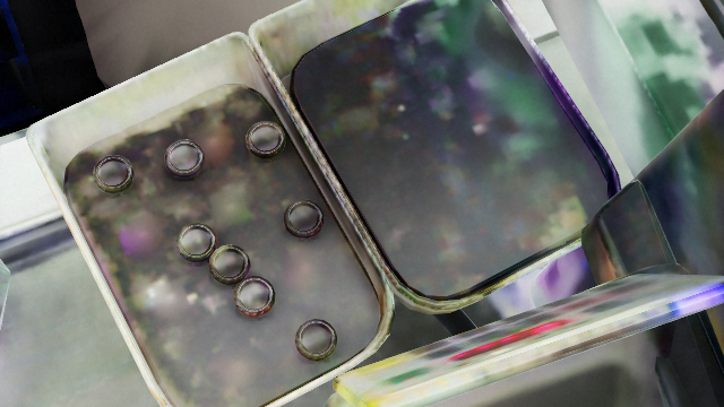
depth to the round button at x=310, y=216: 0.41 meters
